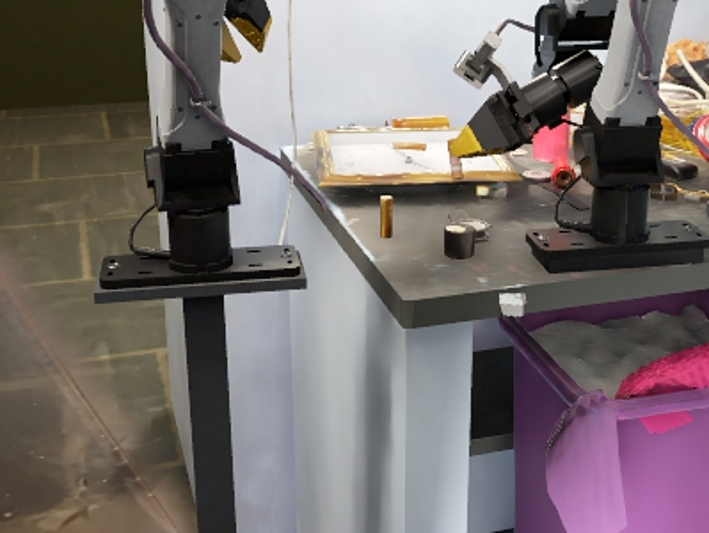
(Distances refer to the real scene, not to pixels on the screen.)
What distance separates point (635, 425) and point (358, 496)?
1.303ft

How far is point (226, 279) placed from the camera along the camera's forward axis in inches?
42.03

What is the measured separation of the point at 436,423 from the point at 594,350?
0.284m

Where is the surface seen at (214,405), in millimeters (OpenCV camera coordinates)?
(-149, 148, 1133)

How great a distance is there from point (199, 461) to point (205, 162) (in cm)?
33.5

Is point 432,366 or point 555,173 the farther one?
point 555,173

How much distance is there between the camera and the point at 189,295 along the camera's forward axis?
1.062m

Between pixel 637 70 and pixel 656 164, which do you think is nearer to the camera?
pixel 637 70

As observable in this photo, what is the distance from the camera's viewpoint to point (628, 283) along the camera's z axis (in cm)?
113.1

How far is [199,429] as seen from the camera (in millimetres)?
1141

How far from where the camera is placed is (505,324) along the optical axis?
134.5 cm

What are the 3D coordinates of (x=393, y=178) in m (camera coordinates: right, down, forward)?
(0.050, -0.112, 1.327)

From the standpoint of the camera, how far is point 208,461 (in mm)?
1156

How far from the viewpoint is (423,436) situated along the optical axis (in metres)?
1.149

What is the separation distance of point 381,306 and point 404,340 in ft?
0.274

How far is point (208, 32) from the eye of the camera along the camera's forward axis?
93.8 cm

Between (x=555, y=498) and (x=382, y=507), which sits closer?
(x=555, y=498)
